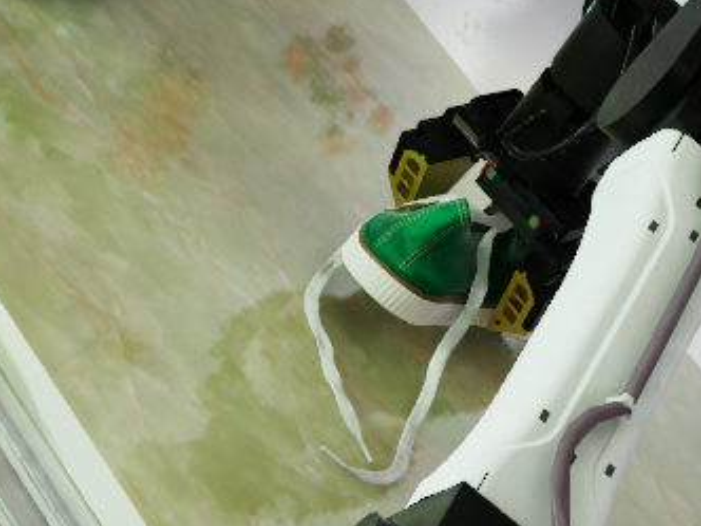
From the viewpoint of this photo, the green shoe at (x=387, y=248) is 1.28 m away.
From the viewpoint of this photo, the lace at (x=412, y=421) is 1.30 m away.
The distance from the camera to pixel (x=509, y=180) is 1.32 m.
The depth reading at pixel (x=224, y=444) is 1.15 m.
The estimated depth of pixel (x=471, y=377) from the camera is 1.40 m.
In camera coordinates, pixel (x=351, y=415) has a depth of 1.25 m.
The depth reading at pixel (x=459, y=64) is 1.78 m.
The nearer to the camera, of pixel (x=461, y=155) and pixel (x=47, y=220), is pixel (x=47, y=220).
